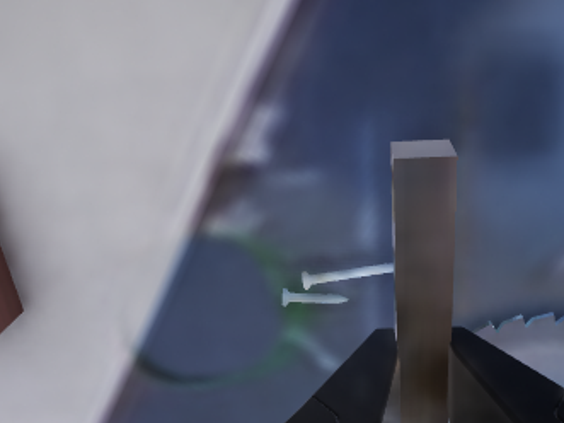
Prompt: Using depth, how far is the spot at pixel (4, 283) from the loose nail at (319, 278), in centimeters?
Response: 9.1 cm

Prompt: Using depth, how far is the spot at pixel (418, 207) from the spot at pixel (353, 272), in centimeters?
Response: 7.3 cm

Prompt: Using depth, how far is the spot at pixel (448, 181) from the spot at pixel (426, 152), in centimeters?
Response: 0.6 cm

